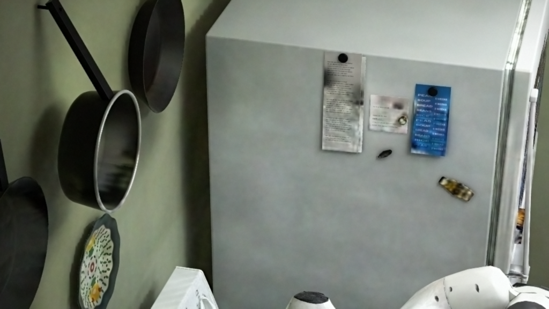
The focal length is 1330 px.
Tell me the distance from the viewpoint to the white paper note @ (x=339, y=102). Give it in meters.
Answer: 3.00m or so.
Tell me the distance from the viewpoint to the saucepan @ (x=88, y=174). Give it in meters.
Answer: 2.28m or so.
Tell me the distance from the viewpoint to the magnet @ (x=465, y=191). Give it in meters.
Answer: 3.03m or so.
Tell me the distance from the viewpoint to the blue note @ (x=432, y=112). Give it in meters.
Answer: 2.95m or so.
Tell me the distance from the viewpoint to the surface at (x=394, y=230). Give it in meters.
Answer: 3.14m or so.
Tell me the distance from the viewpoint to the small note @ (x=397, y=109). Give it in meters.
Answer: 2.98m or so.
